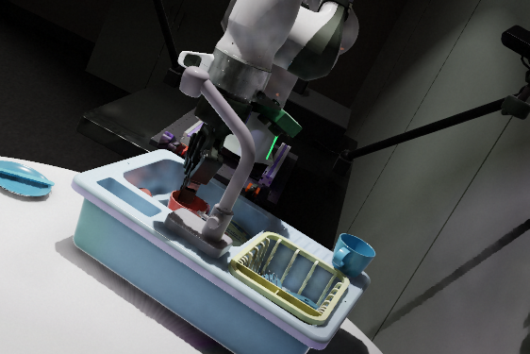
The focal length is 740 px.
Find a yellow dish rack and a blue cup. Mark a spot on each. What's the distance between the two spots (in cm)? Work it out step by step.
Yellow dish rack: at (290, 306), depth ≈ 89.9 cm
Blue cup: at (347, 261), depth ≈ 105.3 cm
Difference in the image plane ≈ 10.2 cm
Depth difference = 105.3 - 89.9 = 15.4 cm
Straight-line distance = √(difference in the image plane² + depth difference²) = √(10.2² + 15.4²) = 18.5 cm
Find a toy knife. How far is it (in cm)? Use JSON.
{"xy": [16, 174], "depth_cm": 109.6}
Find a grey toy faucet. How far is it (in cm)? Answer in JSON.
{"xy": [186, 227], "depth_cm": 94.3}
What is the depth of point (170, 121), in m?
1.82
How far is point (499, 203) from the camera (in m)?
2.06
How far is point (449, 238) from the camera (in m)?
2.30
